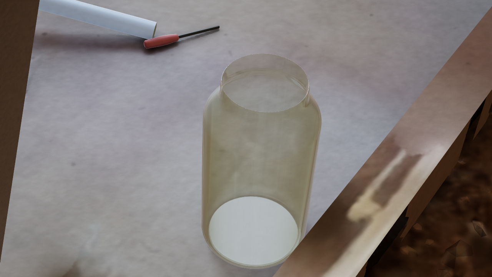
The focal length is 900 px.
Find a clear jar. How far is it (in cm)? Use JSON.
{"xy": [252, 230], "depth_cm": 97.5}
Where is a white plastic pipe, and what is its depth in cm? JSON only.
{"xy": [138, 27], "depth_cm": 129.0}
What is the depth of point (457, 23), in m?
1.373
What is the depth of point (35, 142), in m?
1.157
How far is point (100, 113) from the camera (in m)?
1.200
